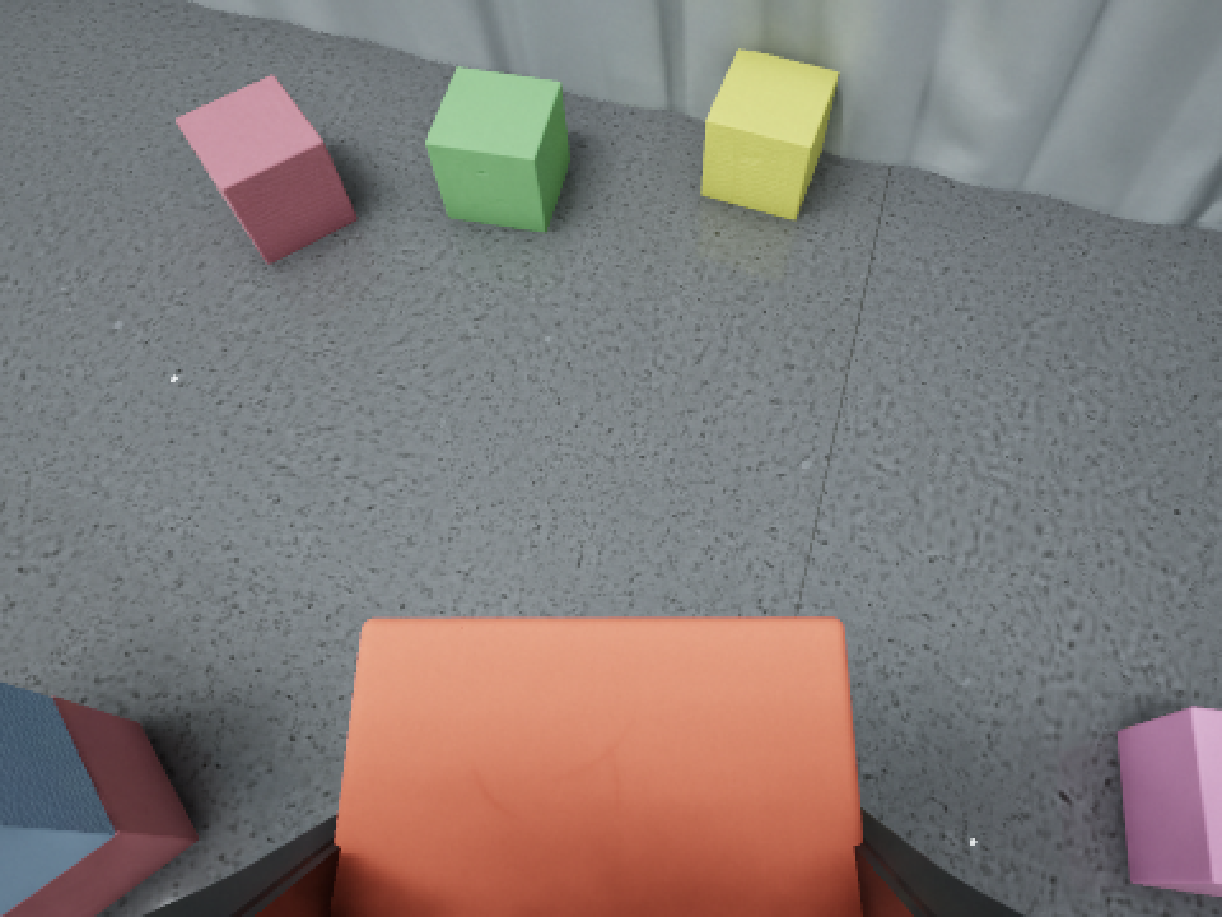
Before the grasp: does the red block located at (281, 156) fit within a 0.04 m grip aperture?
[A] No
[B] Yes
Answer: [A] No
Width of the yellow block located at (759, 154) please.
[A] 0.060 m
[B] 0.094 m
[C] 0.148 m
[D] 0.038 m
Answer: [A] 0.060 m
